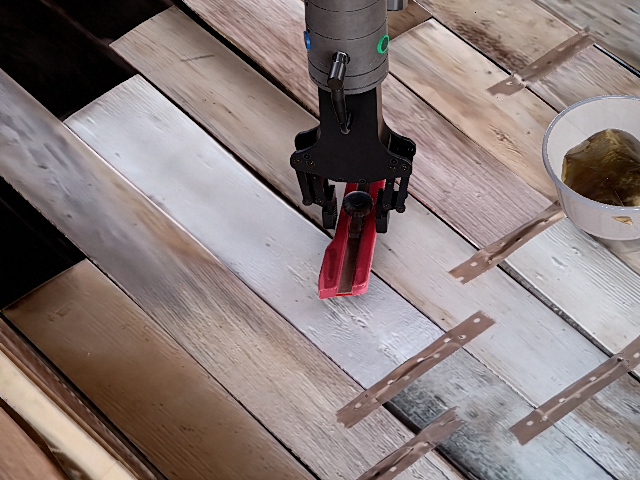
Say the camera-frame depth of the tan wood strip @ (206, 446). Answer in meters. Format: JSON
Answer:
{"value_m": 1.71}
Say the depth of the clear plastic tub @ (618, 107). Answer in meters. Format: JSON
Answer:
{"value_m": 1.84}
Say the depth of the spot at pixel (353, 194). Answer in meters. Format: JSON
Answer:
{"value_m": 1.82}
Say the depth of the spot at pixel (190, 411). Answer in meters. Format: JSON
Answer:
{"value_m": 1.73}
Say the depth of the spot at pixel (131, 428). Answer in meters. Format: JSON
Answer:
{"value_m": 1.72}
